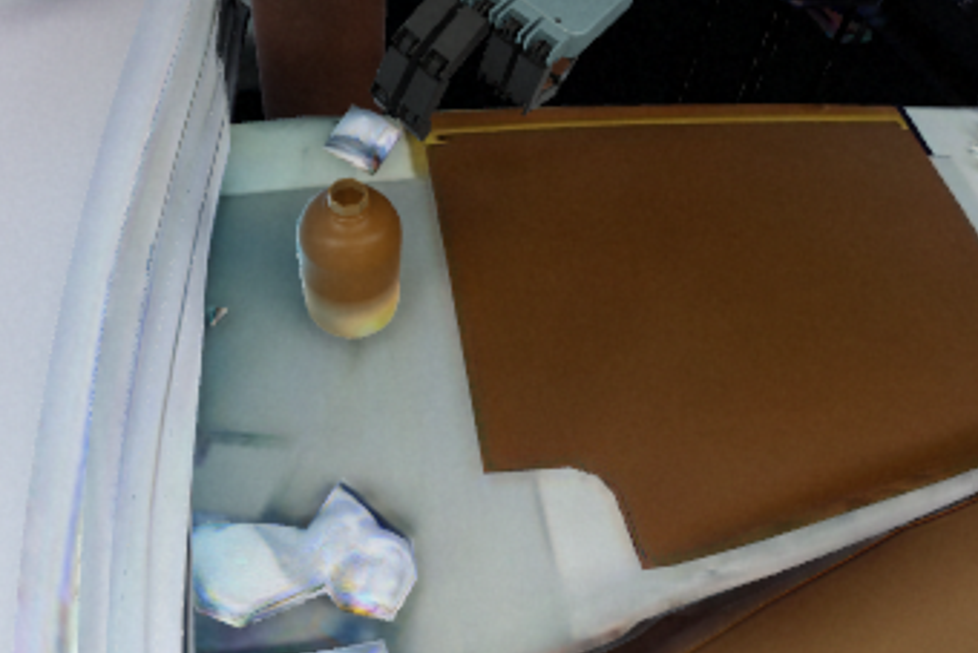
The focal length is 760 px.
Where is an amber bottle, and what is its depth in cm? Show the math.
Pixel: (358, 222)
Edge pixels: (299, 258), (399, 258)
Size in pixels = 399 - 299 = 100 px
True size ~ 6.3 cm
Depth = focal length * true size / size in pixels = 760 * 6.3 / 100 = 47.9 cm
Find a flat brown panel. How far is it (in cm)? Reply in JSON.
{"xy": [717, 268], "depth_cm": 59.7}
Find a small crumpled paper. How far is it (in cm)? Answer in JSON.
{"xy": [352, 139], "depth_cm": 63.2}
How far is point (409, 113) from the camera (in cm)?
54.2
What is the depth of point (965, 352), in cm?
56.4
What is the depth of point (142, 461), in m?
0.37
